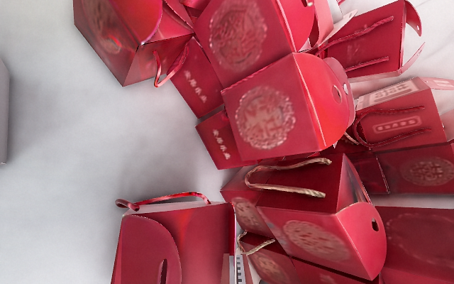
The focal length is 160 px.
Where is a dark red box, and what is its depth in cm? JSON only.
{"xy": [338, 217], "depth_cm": 13.6}
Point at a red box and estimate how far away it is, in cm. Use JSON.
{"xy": [138, 45], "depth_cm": 15.3}
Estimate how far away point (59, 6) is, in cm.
19.2
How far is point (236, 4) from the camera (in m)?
0.155
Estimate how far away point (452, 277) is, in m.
0.130
